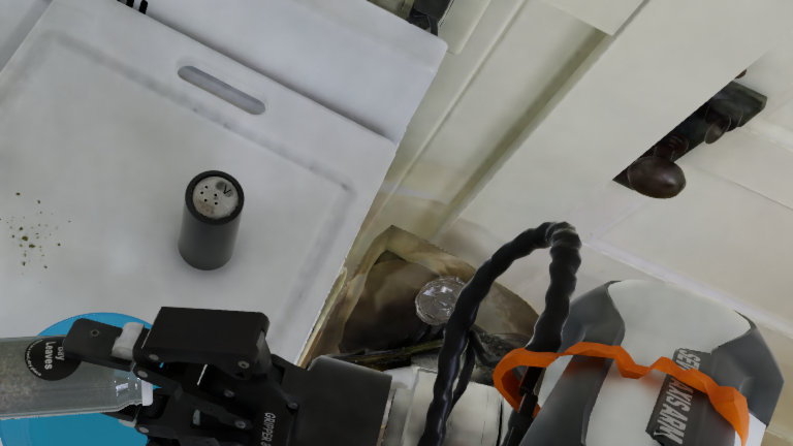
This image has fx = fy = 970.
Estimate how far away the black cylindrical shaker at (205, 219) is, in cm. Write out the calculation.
Actual size ≈ 3.8 cm
Edge pixels: (181, 216), (239, 224)
Size in pixels = sqrt((239 - 181)^2 + (224 - 216)^2) = 59 px
Distance = focal length * actual size / size in pixels = 970 * 3.8 / 59 = 62.5 cm
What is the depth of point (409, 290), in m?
0.902
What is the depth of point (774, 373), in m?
0.395
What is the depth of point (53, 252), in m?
0.678
